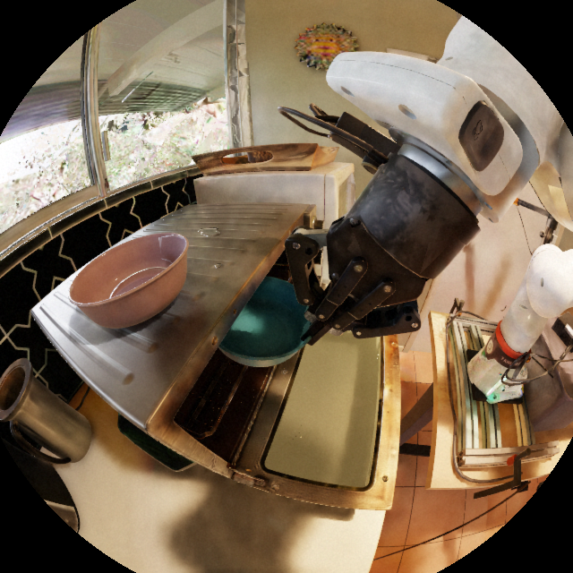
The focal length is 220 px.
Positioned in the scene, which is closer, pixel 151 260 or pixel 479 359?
pixel 151 260

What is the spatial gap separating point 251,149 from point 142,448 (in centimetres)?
63.7

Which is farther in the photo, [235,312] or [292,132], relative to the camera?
[292,132]

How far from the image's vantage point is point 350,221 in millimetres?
132

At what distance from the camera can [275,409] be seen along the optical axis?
267mm

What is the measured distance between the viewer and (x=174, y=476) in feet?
0.732

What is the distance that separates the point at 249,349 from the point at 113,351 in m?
0.134

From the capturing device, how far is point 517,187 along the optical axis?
0.194 feet

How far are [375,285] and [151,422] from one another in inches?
6.43

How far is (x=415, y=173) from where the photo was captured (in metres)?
0.086

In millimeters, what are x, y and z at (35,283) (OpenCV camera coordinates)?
(-473, -6, 225)

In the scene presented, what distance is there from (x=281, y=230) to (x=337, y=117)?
0.161 meters

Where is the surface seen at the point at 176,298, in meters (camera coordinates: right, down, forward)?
(-0.092, 0.010, 0.172)

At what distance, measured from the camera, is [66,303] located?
6.68 inches

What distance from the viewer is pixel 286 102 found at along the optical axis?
0.816 m

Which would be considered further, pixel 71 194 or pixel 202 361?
pixel 71 194

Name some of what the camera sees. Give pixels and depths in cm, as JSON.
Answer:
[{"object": "sun wall ornament", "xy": [310, 44], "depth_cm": 57.3}, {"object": "pink container", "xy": [106, 286], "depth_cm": 17.1}, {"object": "metal container", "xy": [79, 425], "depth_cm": 22.1}, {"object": "wooden tray", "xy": [304, 154], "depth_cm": 44.6}, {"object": "oven rack", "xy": [234, 389], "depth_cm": 21.4}]

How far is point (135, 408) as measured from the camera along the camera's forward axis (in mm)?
90
